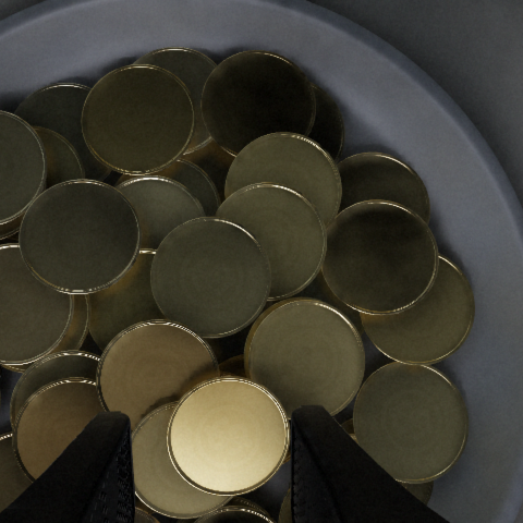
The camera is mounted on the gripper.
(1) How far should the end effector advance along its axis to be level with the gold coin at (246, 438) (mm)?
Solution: 44 millimetres
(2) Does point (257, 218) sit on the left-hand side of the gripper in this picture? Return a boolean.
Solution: False
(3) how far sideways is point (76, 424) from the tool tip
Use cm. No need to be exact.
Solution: 4 centimetres to the left
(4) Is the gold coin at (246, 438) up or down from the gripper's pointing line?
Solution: Down
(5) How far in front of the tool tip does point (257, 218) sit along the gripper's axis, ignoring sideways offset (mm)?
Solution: 70 millimetres
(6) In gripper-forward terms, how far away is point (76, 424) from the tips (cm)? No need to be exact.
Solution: 5 centimetres
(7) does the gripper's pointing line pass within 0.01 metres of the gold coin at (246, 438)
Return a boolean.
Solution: False
